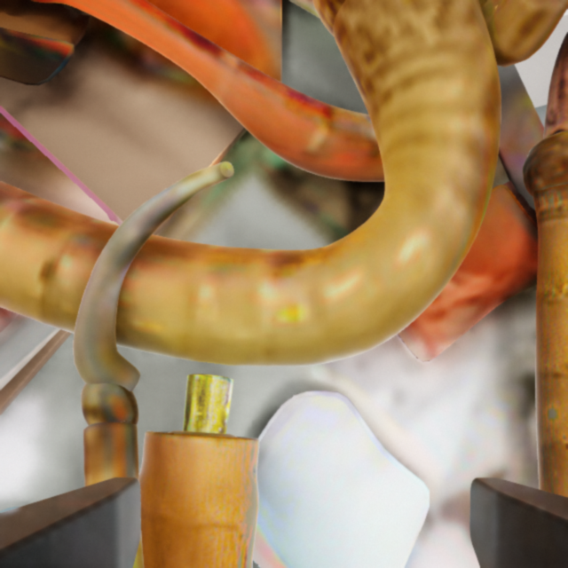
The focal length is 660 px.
> Is the gripper lined up with the small pipe located at <99, 301> to within 3 cm? True or false?
False
> Align with the surface at <338, 535>: left or right? Tell me briefly.
In this image, the surface at <338, 535> sits on the gripper's right.
> What's the distance from the claw tips to the surface at <297, 327>? Tell me briefly.
Distance from the claw tips to the surface at <297, 327> is estimated at 8.8 cm.
> Relative to my gripper, is the surface at <553, 119> on the left or the right? Tell me briefly.
The surface at <553, 119> is positioned to the gripper's right.
